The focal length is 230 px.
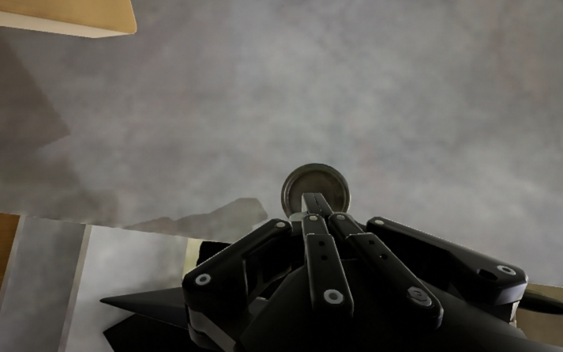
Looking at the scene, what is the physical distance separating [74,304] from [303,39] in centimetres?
65.1

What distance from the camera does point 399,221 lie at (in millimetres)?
193

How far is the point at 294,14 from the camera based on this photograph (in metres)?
0.254

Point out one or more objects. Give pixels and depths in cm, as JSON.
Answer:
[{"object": "dark hanging garment", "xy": [139, 304], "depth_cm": 44.1}]

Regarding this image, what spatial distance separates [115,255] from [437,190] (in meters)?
0.671

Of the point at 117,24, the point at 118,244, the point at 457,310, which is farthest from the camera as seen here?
the point at 118,244

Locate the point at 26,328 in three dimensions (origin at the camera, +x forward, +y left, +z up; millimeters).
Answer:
(546, 630, -377)

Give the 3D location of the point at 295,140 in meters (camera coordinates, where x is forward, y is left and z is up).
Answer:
(0.225, -0.013, 0.034)

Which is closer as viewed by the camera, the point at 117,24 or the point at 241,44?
the point at 117,24

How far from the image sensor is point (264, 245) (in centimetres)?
10.2

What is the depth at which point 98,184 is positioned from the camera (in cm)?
25.9

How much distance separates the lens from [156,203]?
0.240 metres

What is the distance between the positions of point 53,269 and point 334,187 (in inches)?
31.46

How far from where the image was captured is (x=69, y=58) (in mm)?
312

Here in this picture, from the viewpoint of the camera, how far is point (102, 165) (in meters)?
0.264

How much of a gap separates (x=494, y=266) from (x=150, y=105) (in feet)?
1.038

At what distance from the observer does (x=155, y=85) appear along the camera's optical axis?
273 millimetres

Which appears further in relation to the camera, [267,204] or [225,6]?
[225,6]
